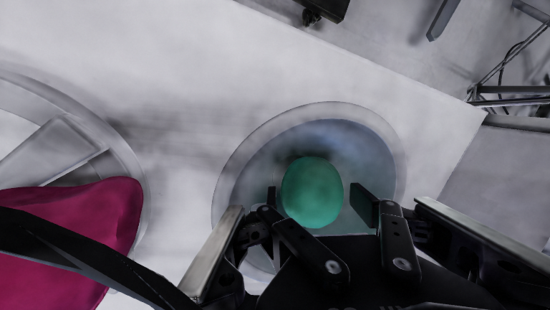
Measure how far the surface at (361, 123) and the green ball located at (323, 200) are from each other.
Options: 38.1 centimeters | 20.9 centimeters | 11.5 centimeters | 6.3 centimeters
6.3 centimeters
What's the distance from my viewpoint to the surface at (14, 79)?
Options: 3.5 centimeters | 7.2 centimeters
7.2 centimeters
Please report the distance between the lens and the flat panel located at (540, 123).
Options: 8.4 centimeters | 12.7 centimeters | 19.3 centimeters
12.7 centimeters
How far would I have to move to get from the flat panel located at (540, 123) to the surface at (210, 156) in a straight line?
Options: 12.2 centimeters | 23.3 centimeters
23.3 centimeters
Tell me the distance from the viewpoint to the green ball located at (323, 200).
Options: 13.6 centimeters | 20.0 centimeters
13.6 centimeters
